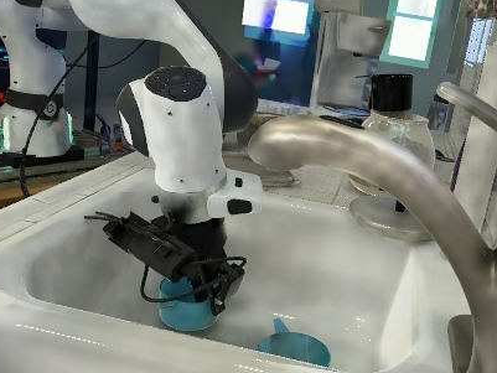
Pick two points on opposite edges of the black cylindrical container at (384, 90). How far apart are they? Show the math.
True span ≈ 6.3 cm
Edge pixels: (384, 74), (384, 111)
Span in the image = 111 − 74 = 37 px
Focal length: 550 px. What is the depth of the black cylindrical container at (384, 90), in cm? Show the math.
Distance from the camera = focal length × true span / span in the image = 550 × 6.3 / 37 = 93.6 cm
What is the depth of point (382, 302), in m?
0.836
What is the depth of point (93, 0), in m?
0.767
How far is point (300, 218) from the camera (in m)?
0.857
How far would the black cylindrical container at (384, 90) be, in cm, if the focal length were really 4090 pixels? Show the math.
Distance from the camera = focal length × true span / span in the image = 4090 × 6.3 / 37 = 696.4 cm
